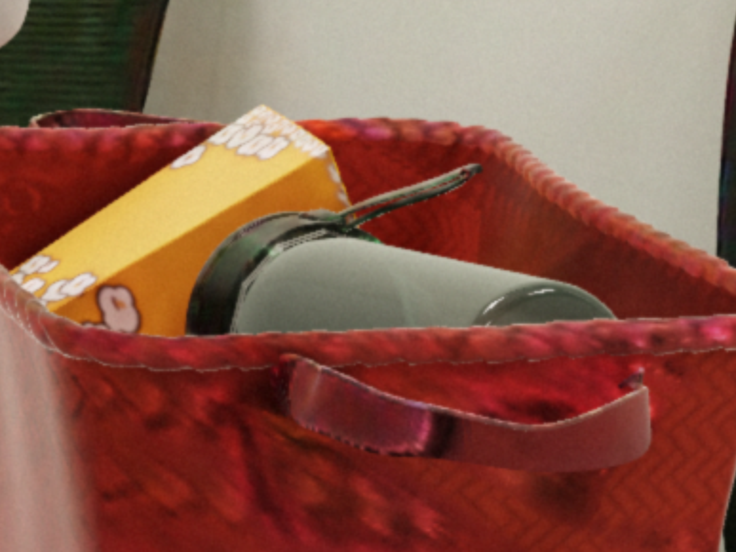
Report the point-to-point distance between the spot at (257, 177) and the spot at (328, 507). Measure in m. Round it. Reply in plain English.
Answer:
The distance is about 0.3 m.
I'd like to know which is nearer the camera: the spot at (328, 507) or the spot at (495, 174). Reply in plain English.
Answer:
The nearer one is the spot at (328, 507).
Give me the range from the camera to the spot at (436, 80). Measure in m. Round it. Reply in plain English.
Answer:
It's roughly 2.6 m from the lens.
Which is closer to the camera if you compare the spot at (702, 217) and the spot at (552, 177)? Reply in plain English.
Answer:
Looks like the spot at (552, 177).
